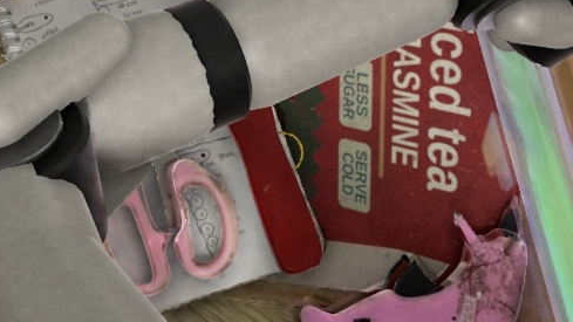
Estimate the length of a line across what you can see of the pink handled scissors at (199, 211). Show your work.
Actual size ≈ 6.9 cm
Opposite edges: (187, 159), (216, 276)
Apparent size = sqrt((216 - 187)^2 + (276 - 159)^2) = 121 px
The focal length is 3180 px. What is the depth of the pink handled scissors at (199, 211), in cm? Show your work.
Depth = focal length * actual size / apparent size = 3180 * 6.9 / 121 = 181.3 cm
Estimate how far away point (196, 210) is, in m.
1.817
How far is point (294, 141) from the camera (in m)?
1.840
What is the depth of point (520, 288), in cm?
180.4
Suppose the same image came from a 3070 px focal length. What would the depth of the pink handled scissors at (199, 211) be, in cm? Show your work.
Depth = focal length * actual size / apparent size = 3070 * 6.9 / 121 = 175.1 cm
